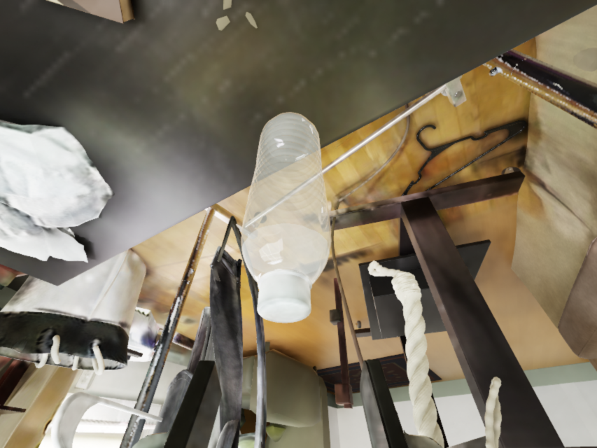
Which is the closer of the two, the white rope @ (419, 402) or the spot at (210, 213)? Return JSON.

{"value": "white rope @ (419, 402)"}

Which of the spot at (390, 446) or the white cloth @ (25, 180) is the shorter distance from the camera? Return JSON.

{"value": "spot at (390, 446)"}

How far off is the clear plastic water bottle @ (288, 164) from whoever took this picture in inches? Return JSON.

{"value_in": 7.2}

Report the depth value at the spot at (489, 344). Answer in inches. Return JSON.

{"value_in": 19.9}

Compute the depth of the spot at (185, 148) in camera coordinates. Answer in inches. Return JSON.

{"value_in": 11.1}

What's the range from the camera to the spot at (429, 238) in inches? Return JSON.

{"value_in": 27.7}

Range to the spot at (30, 208) in inches? Return JSON.

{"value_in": 12.6}

